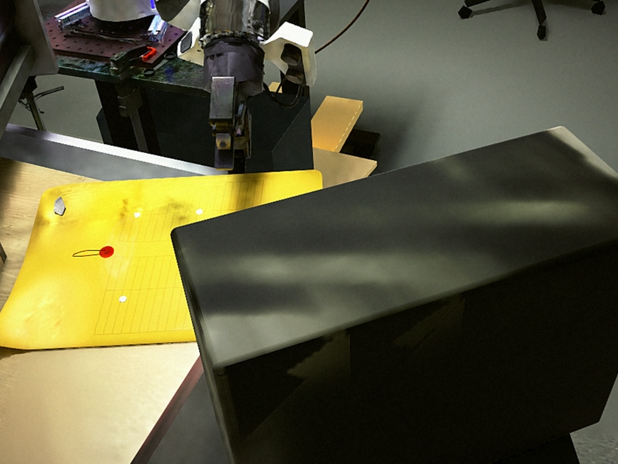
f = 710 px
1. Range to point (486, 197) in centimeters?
around 30.9 cm
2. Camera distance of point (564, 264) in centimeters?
around 28.0 cm
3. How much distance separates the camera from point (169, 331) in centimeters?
around 75.8 cm
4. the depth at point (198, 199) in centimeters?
around 87.7 cm
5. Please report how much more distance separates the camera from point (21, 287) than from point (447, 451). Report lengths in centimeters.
around 46.5 cm
